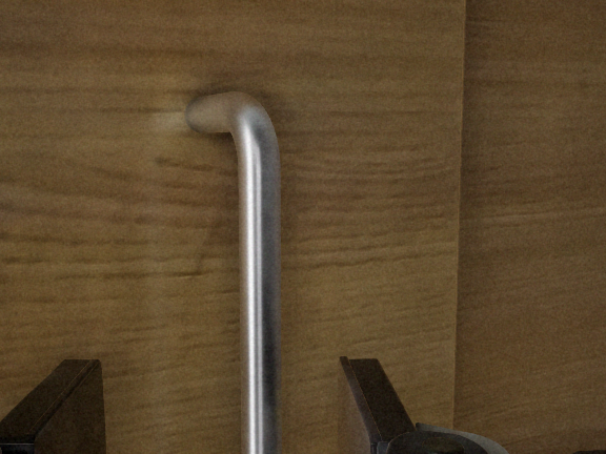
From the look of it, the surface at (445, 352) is 193 millimetres from the camera.
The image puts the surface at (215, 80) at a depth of 151 millimetres.
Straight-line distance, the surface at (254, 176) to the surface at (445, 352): 95 millimetres.
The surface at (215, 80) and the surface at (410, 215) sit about 64 millimetres from each other.
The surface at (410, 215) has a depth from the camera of 182 millimetres.
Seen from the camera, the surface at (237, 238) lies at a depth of 157 millimetres.
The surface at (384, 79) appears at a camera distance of 173 millimetres.
